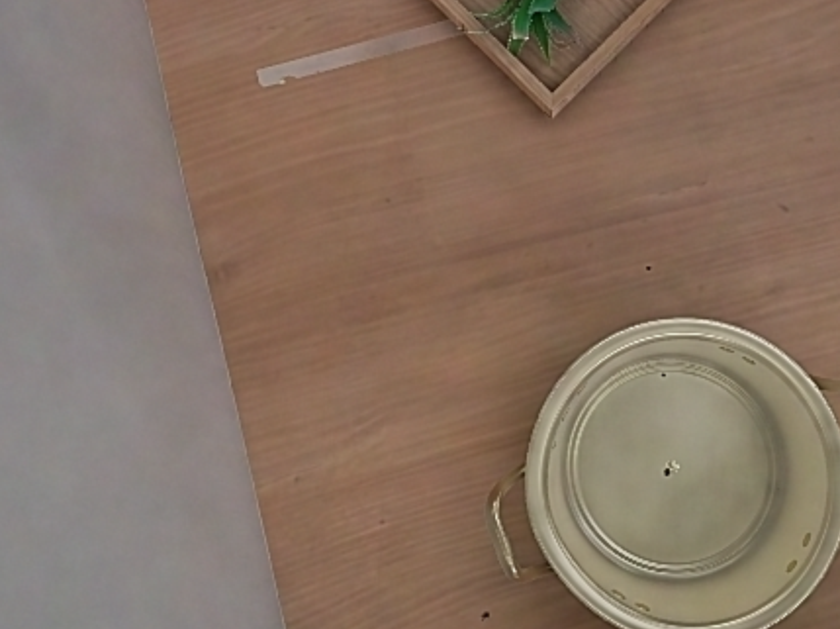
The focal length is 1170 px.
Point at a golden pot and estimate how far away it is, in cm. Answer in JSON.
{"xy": [688, 459], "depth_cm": 67.5}
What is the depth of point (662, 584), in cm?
66.0
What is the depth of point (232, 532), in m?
0.619
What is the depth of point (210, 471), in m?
0.609
